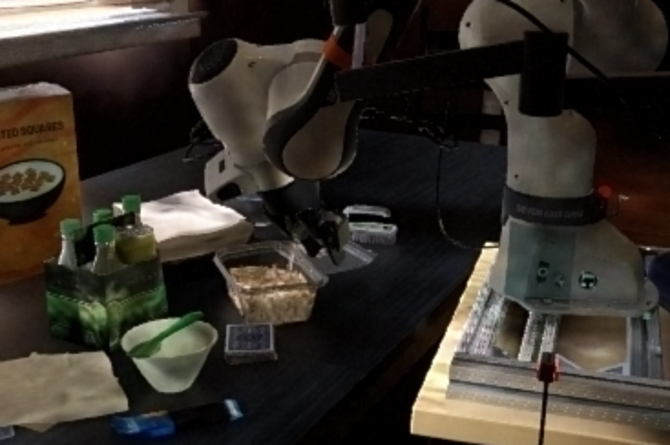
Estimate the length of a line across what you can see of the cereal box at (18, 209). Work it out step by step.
Physical size ~ 30.4 cm
Edge pixels: (4, 87), (27, 276)
Size in the image = sqrt((27 - 4)**2 + (276 - 87)**2) = 190 px
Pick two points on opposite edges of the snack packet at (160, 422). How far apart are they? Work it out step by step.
Physical size ~ 14.2 cm
Edge pixels: (115, 429), (240, 411)
Size in the image = sqrt((240 - 115)**2 + (429 - 411)**2) = 126 px
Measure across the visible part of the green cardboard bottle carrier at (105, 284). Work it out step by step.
Physical size ~ 15.6 cm
Edge pixels: (45, 293), (162, 276)
Size in the image = sqrt((162 - 45)**2 + (293 - 276)**2) = 118 px
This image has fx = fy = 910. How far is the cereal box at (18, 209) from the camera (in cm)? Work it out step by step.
Depth = focal length * physical size / size in the image = 910 * 30.4 / 190 = 145.6 cm
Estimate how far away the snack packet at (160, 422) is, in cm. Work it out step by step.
Depth = focal length * physical size / size in the image = 910 * 14.2 / 126 = 102.6 cm
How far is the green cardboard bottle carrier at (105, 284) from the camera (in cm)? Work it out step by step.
Depth = focal length * physical size / size in the image = 910 * 15.6 / 118 = 120.3 cm
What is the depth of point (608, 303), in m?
1.16
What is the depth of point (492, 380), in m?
1.02
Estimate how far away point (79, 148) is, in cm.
276.2
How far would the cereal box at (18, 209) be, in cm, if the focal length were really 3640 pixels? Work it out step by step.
Depth = focal length * physical size / size in the image = 3640 * 30.4 / 190 = 582.4 cm
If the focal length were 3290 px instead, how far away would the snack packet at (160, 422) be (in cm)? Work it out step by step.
Depth = focal length * physical size / size in the image = 3290 * 14.2 / 126 = 370.8 cm
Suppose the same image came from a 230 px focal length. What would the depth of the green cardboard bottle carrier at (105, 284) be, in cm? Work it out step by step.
Depth = focal length * physical size / size in the image = 230 * 15.6 / 118 = 30.4 cm
